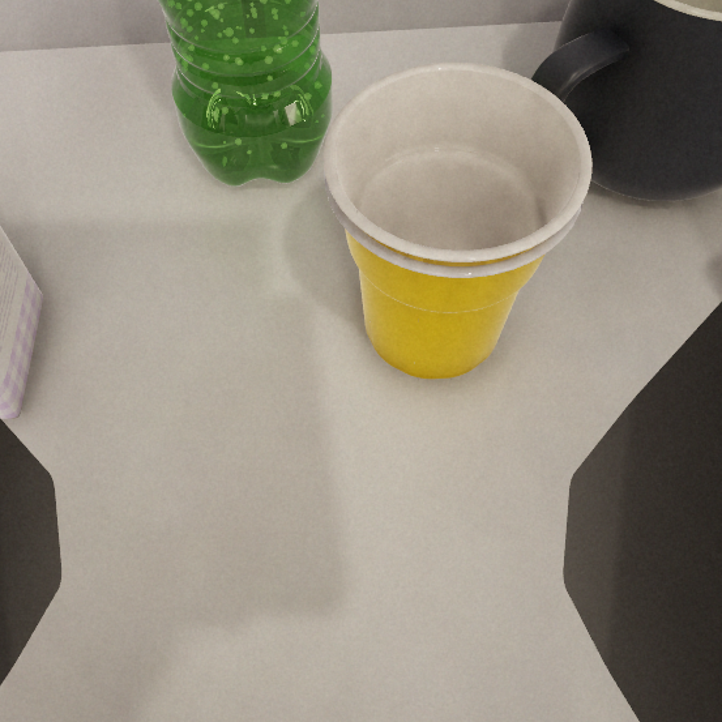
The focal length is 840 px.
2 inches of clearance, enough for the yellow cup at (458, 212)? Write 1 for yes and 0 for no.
0

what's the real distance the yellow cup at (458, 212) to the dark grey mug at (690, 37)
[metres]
Around 0.091 metres.

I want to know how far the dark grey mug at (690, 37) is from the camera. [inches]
Around 10.5 inches.

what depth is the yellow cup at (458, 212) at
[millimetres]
Around 294 millimetres.

